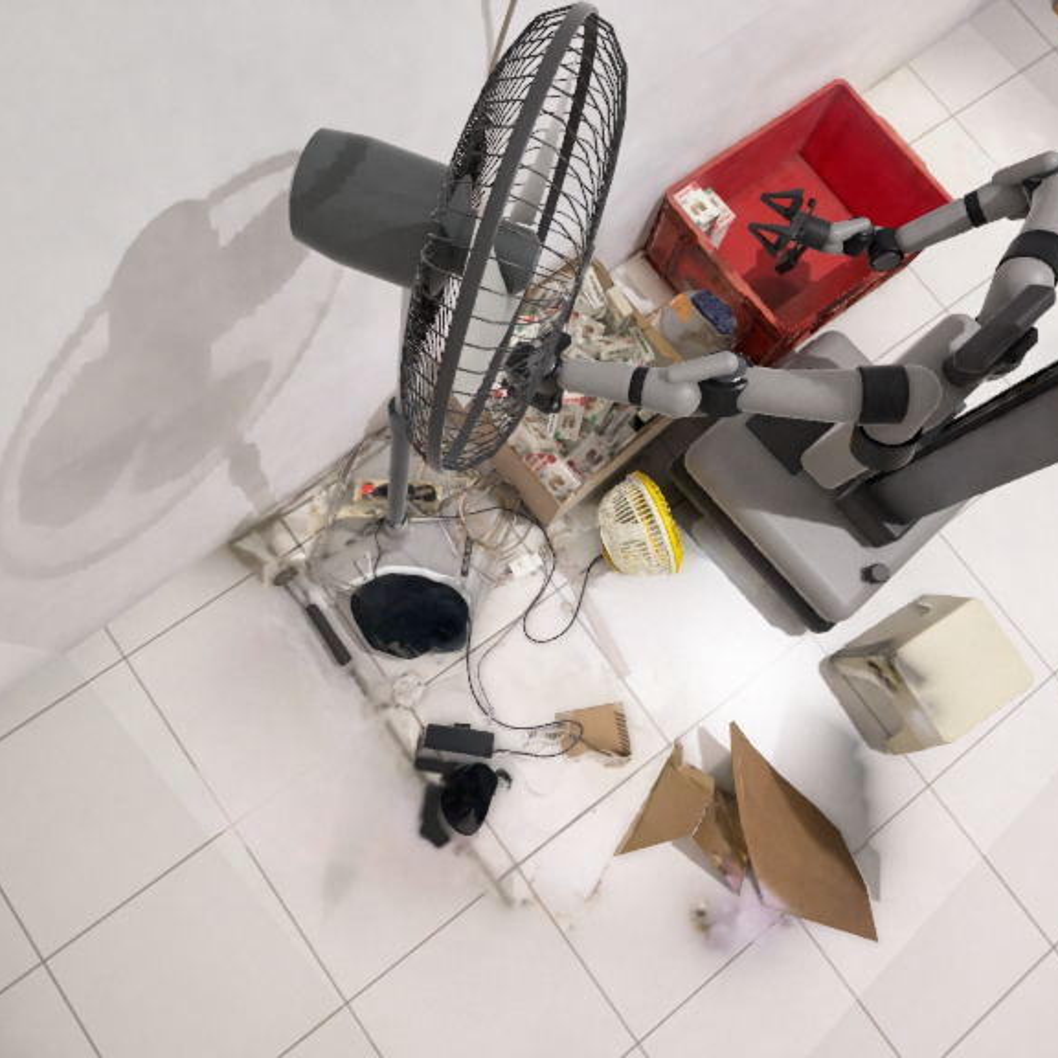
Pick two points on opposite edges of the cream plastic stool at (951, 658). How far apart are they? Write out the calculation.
True size ≈ 26.2 cm
Edges: (891, 699), (999, 626)
Size in pixels = √((999 − 891)² + (699 − 626)²) = 130 px
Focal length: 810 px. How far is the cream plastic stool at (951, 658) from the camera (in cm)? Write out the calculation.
Distance from the camera = focal length × true size ÷ size in pixels = 810 × 26.2 ÷ 130 = 163.2 cm
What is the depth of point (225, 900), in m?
1.566
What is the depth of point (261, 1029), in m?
1.524
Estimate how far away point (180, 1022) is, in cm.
151.5
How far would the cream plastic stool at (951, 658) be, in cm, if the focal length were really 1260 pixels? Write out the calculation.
Distance from the camera = focal length × true size ÷ size in pixels = 1260 × 26.2 ÷ 130 = 253.9 cm
